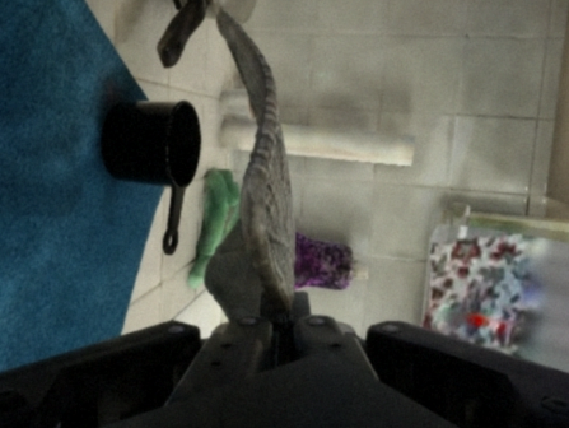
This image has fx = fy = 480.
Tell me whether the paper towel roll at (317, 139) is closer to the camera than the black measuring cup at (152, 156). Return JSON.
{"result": false}
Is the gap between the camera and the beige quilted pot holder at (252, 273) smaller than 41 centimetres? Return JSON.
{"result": true}
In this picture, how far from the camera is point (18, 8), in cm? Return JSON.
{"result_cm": 29.2}
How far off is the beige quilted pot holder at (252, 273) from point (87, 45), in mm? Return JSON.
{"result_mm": 223}
